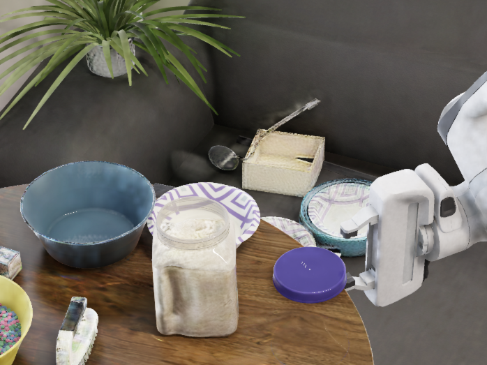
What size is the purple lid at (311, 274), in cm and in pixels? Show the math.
Actual size: about 9.4 cm
Endpoints: (272, 274), (346, 274)
Apparent size = 346 - 272 = 74 px
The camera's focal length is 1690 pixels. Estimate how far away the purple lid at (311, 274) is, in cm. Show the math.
Depth = focal length * actual size / apparent size = 1690 * 9.4 / 74 = 214.7 cm
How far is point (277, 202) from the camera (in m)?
3.304
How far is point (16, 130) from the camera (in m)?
3.204
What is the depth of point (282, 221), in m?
3.206
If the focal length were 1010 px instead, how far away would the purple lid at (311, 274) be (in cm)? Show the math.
Depth = focal length * actual size / apparent size = 1010 * 9.4 / 74 = 128.3 cm
